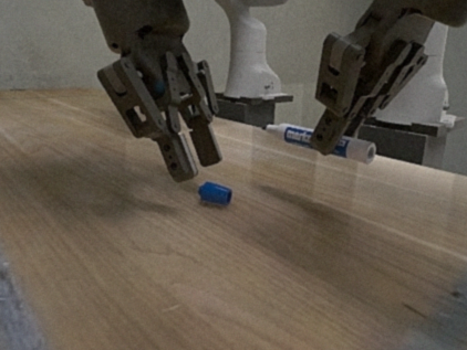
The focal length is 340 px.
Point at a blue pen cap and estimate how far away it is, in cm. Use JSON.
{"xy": [217, 197], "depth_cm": 29.7}
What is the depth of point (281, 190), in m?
0.35
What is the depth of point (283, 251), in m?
0.23
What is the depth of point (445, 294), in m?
0.20
